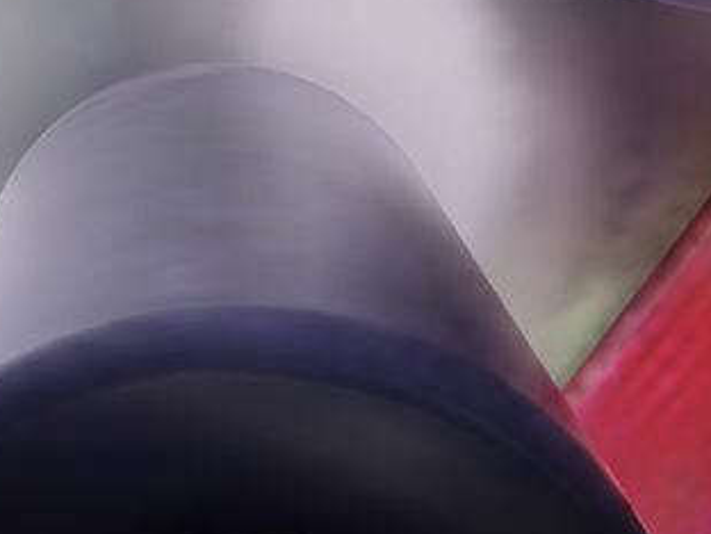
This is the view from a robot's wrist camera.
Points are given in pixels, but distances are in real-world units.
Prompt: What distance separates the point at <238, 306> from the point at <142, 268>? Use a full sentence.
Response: A straight line from the point at <238, 306> to the point at <142, 268> would be 0.4 inches long.

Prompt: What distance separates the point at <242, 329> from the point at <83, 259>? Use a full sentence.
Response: A straight line from the point at <242, 329> to the point at <83, 259> would be 0.7 inches long.

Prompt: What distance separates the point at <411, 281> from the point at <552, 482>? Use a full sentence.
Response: A straight line from the point at <411, 281> to the point at <552, 482> would be 0.6 inches long.

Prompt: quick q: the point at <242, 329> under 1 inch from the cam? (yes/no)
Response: No.

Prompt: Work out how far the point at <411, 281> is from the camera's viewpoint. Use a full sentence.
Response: In camera coordinates, the point at <411, 281> has a depth of 2.8 inches.

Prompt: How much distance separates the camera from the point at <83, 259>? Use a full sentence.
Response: The distance between the lens and the point at <83, 259> is 2.8 inches.

